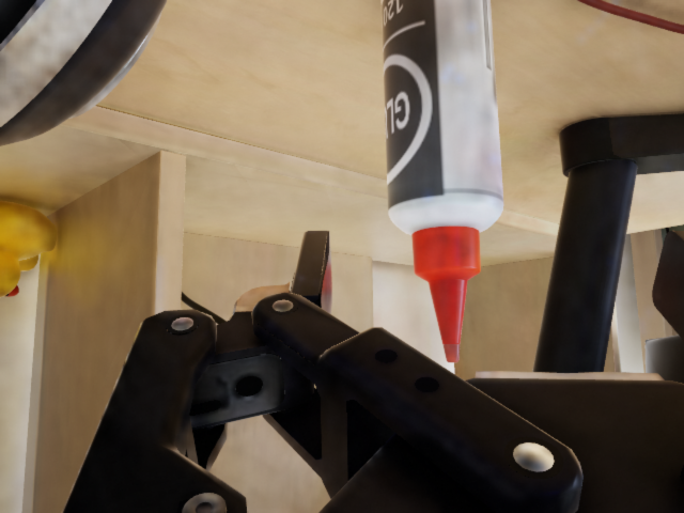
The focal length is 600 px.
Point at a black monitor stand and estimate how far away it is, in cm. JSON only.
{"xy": [587, 237], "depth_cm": 37.1}
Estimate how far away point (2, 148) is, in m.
0.372
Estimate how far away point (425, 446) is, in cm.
8.0
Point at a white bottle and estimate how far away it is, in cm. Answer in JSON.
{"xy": [422, 74], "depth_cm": 20.9}
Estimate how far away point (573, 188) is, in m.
0.387
